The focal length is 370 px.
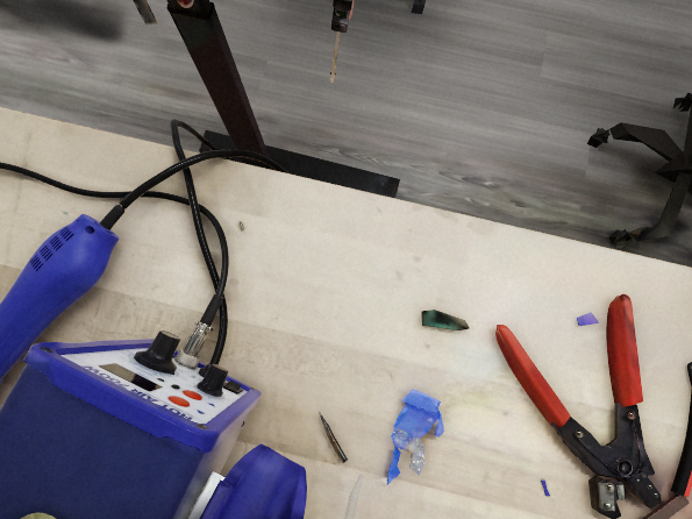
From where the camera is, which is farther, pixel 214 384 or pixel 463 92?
pixel 463 92

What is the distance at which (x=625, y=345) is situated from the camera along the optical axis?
303 mm

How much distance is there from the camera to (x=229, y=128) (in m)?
1.042

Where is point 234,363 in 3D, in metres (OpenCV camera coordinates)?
(-0.093, 0.087, 0.294)

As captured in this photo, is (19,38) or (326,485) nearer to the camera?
(326,485)

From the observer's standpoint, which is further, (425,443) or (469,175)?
(469,175)

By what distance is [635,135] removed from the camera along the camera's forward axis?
1289 mm

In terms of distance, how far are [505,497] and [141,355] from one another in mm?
294

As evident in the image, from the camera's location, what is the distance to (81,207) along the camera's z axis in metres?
0.313

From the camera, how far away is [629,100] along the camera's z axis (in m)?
1.461

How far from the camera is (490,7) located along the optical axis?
59.45 inches

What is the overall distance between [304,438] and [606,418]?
24.8cm

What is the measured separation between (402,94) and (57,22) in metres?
1.317

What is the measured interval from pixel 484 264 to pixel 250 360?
0.705 ft

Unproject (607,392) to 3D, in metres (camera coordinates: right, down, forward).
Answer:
(0.216, 0.112, 0.308)

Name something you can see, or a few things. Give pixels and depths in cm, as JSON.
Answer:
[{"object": "red-handled pliers", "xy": [629, 443], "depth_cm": 29.4}, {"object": "white stick", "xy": [351, 499], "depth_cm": 27.2}, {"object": "dark green tapered shard", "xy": [436, 319], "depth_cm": 30.6}, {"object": "black power cable", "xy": [143, 189], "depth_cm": 28.9}]

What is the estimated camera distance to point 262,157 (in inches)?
14.47

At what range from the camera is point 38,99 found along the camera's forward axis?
132.5 centimetres
